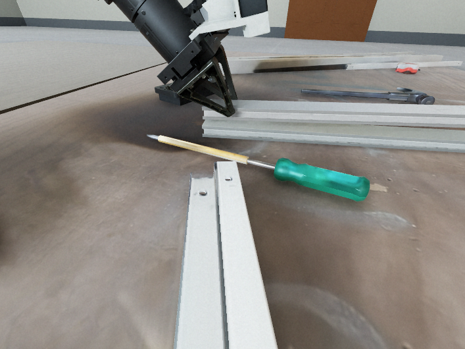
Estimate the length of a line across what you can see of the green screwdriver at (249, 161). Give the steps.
Physical size ≈ 26.3 cm
Edge pixels: (158, 140), (368, 190)
Size in the image = sqrt((368 - 158)^2 + (190 - 140)^2) = 216 px
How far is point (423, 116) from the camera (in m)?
0.288
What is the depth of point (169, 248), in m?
0.169
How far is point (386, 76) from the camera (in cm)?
79.4
